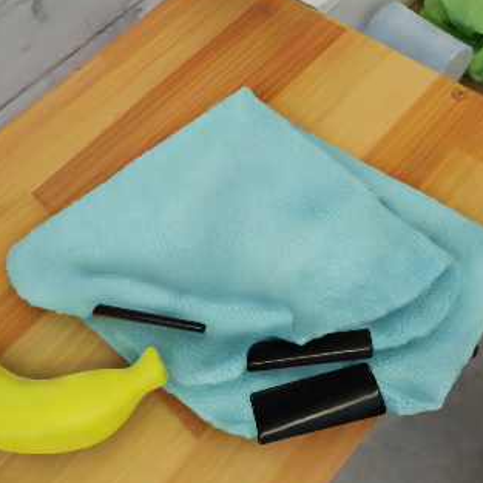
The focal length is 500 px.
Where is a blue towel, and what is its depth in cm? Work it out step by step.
Position in the image: (386, 290)
Edges: (104, 183), (452, 386)
Size in the image = sqrt((452 - 104)^2 + (386 - 183)^2) = 403 px
Actual size: about 17.2 cm
Distance = focal length * actual size / size in the image = 500 * 17.2 / 403 = 21.3 cm
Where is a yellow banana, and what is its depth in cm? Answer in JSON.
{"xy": [73, 403], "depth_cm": 19.0}
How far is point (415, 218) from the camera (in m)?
0.235
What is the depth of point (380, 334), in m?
0.200
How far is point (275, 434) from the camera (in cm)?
18.9
